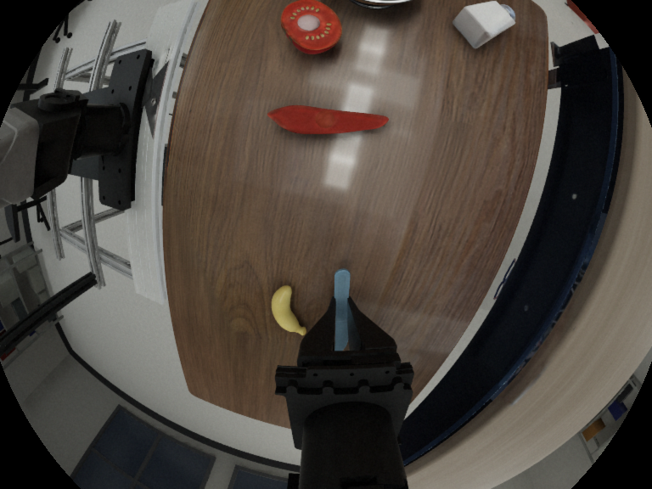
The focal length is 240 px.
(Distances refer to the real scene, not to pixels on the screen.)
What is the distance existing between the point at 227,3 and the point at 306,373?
0.344m

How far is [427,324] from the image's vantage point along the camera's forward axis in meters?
0.253

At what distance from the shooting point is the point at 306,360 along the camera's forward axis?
0.427ft

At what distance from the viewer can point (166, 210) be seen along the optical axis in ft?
0.764

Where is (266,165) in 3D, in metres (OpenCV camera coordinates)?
(-0.055, -0.073, 0.208)

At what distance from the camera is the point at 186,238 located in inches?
9.55

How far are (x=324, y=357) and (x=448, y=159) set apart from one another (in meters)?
0.194

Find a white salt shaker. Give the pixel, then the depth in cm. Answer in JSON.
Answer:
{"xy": [474, 24], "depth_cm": 11.4}

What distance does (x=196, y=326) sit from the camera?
29.0 centimetres

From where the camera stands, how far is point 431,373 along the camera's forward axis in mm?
284

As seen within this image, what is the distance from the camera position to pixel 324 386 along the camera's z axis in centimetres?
11.3

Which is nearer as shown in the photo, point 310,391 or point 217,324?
point 310,391

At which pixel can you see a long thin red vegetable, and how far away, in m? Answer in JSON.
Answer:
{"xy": [308, 118], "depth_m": 0.175}

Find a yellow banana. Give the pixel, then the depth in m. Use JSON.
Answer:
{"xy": [282, 300], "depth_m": 0.236}

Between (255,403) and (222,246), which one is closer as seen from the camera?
(222,246)

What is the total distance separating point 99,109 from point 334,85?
9.68 inches

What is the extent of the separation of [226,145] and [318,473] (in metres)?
0.257

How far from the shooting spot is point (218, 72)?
0.177 m

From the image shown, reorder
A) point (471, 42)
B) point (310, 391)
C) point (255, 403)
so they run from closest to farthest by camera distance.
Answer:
point (310, 391), point (471, 42), point (255, 403)

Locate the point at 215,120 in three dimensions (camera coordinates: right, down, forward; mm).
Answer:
(-109, -122, 195)
